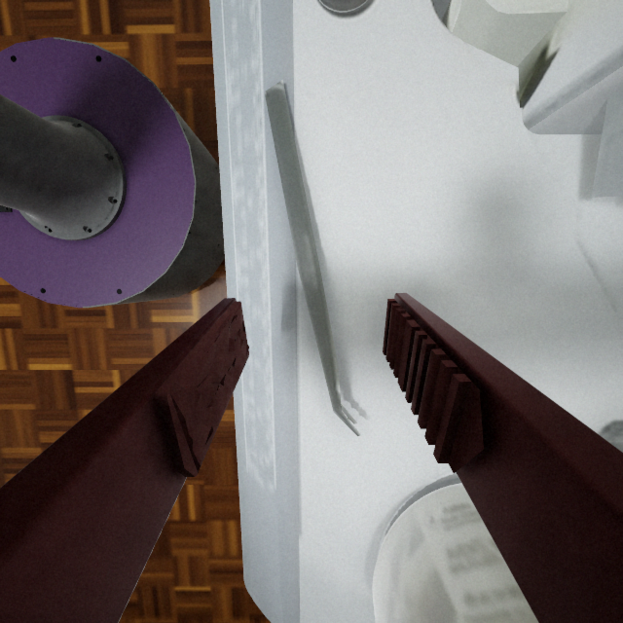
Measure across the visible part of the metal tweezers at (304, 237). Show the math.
True size ~ 13.9 cm
Edges: (271, 87), (345, 423)
Apparent size = sqrt((345 - 271)**2 + (423 - 87)**2) = 344 px
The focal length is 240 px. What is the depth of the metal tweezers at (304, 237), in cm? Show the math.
Depth = focal length * true size / apparent size = 240 * 13.9 / 344 = 9.7 cm
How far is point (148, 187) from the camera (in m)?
0.52
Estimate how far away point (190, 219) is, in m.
0.53
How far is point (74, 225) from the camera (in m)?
0.51
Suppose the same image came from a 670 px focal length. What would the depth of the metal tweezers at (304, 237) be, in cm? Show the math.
Depth = focal length * true size / apparent size = 670 * 13.9 / 344 = 27.1 cm
